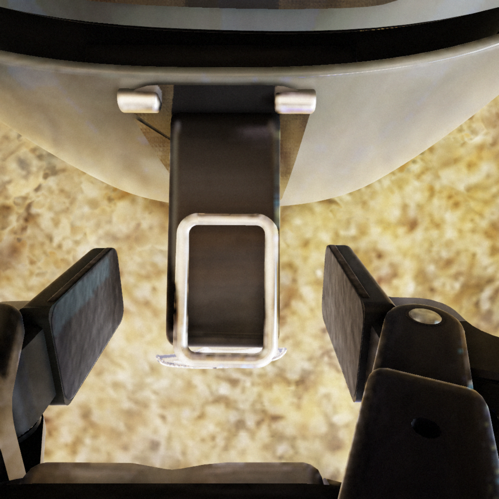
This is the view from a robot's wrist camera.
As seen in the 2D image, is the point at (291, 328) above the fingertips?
no

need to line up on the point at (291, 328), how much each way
right 3.5 cm; down 8.7 cm

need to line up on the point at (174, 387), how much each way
left 4.1 cm; down 12.1 cm

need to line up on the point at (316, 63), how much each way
right 2.7 cm; up 5.8 cm

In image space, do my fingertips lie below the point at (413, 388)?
no

